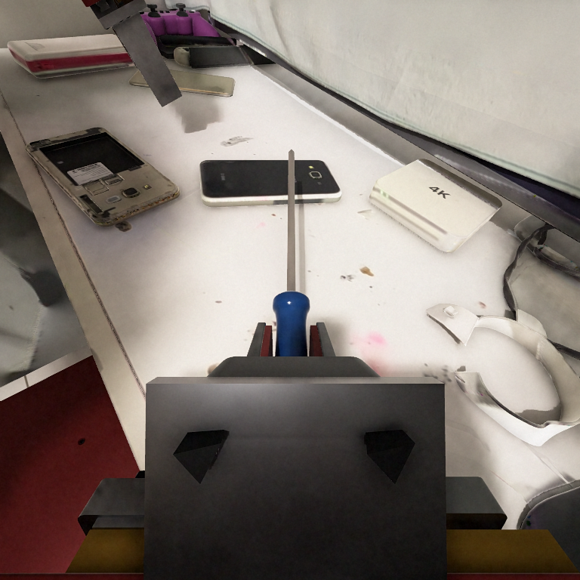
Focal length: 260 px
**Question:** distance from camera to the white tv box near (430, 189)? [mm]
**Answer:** 276

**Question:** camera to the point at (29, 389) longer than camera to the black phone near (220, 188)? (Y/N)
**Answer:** Y

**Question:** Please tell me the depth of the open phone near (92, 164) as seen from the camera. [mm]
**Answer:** 259

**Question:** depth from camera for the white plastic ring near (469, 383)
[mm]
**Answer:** 167

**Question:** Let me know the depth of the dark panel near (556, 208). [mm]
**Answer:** 224

